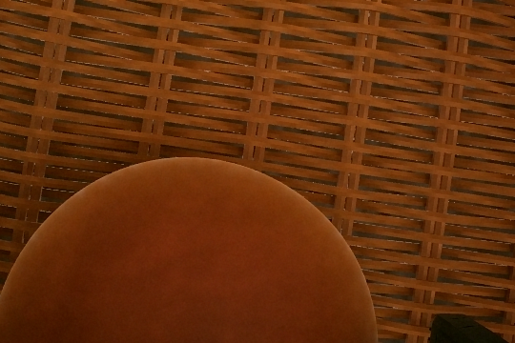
<question>How far should you strafe to line up with the orange brown wicker basket at pixel (438, 199)?</question>
<answer>Close to 0.056 m to the right.</answer>
<question>does the gripper need to shift right to line up with the spot at (446, 160)</question>
<answer>yep</answer>
<question>Is the orange brown wicker basket at pixel (438, 199) higher or lower than the gripper's aim point in the wrist camera, and by what distance?</question>
<answer>You need 0.017 m up.</answer>
<question>How far in front of the tool tip does the orange brown wicker basket at pixel (438, 199) sit along the gripper's axis, ignoring sideways offset?</question>
<answer>Something like 0.033 m.</answer>
